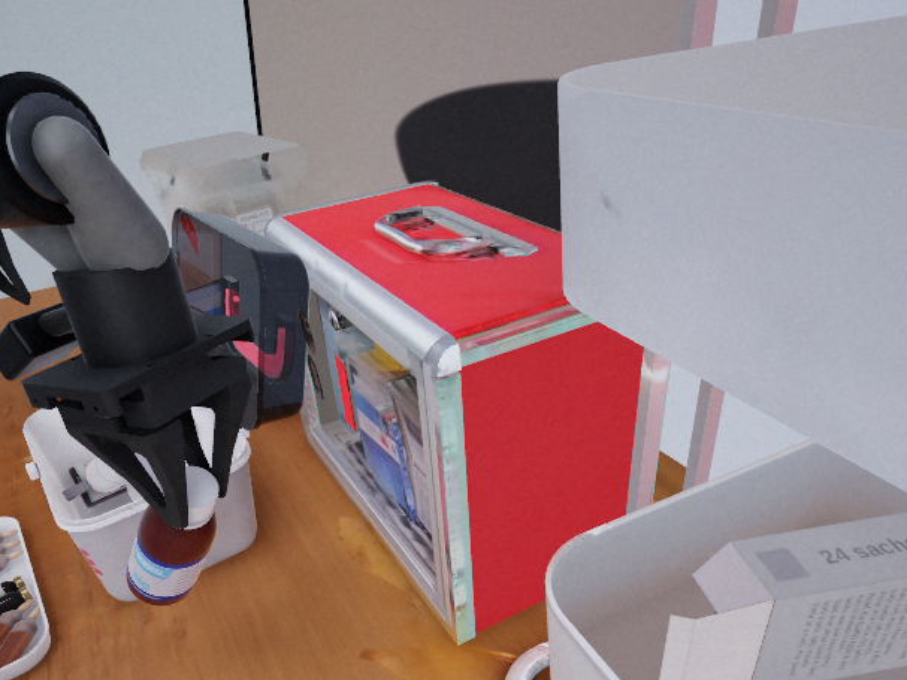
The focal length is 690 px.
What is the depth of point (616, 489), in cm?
52.8
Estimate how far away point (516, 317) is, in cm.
42.0
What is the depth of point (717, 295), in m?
0.208
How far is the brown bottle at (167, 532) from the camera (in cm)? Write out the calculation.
Real span ≈ 4.4 cm
Edge pixels: (139, 521), (209, 549)
Span in pixels = √((209 − 139)² + (549 − 521)²) = 75 px
Distance = focal length × real span ÷ span in pixels = 690 × 4.4 ÷ 75 = 40.5 cm
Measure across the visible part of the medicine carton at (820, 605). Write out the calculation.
Real span ≈ 9.4 cm
Edge pixels: (805, 529), (835, 678)
Span in pixels = √((835 − 805)² + (678 − 529)²) = 152 px
